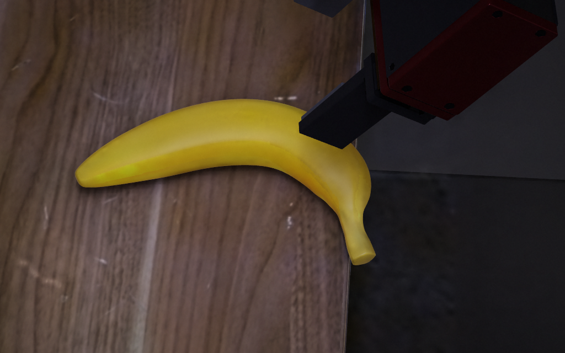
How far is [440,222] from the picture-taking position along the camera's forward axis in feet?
7.399

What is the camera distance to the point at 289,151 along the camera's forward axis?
1.217m

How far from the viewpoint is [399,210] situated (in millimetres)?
2264

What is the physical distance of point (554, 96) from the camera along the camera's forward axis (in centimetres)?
215.1

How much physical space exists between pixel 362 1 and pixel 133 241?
212mm

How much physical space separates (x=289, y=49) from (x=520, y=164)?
0.989 metres

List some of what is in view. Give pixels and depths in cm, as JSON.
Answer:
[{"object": "banana", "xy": [334, 172], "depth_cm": 121.0}]

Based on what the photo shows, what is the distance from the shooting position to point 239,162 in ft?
4.045

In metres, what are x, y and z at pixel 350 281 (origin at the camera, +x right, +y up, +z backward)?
(0.069, -0.106, -2.218)

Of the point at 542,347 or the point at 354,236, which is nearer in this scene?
the point at 354,236

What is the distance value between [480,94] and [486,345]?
111.8 cm

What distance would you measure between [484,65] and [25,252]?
30.3 centimetres

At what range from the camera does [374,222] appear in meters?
2.258

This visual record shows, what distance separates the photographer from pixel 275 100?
1.273m

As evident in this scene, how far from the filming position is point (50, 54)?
1.296 metres

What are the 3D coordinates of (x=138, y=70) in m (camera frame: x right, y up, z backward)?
(-0.084, 0.062, -1.288)

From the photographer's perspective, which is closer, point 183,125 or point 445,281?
point 183,125
